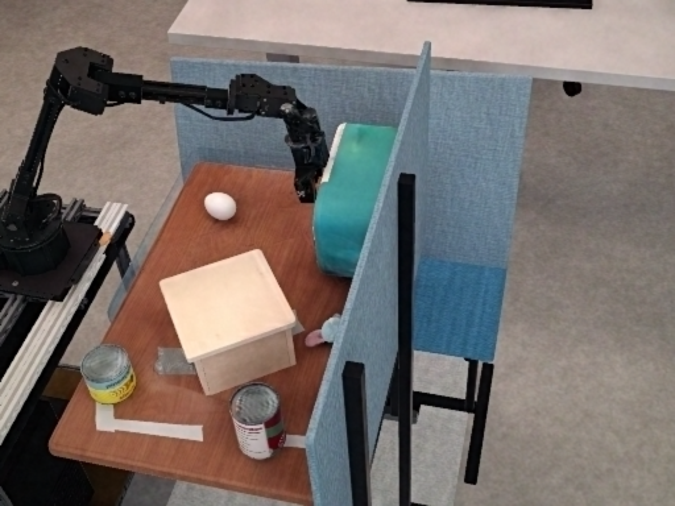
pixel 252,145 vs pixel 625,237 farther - Pixel 625,237
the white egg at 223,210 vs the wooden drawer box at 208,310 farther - The white egg
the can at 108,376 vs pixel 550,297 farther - Pixel 550,297
